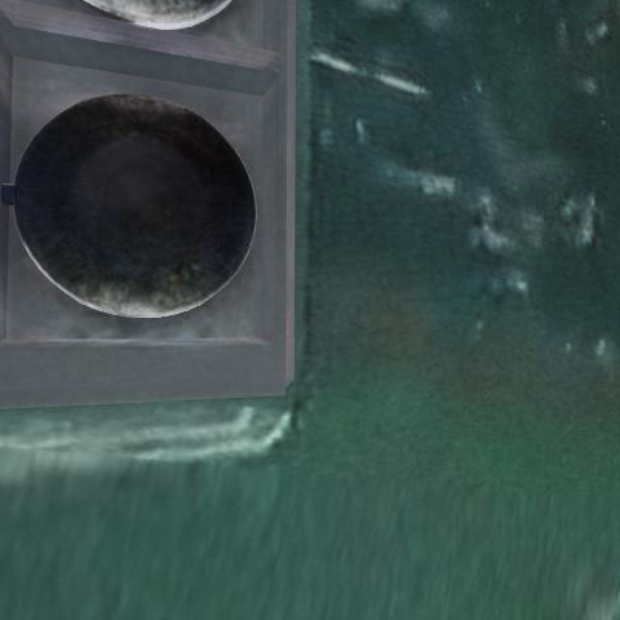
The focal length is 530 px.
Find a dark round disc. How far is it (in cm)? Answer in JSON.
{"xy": [136, 211], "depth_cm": 10.4}
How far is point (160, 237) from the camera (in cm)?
10.6
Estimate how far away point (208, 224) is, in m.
0.109
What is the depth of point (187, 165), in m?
0.108
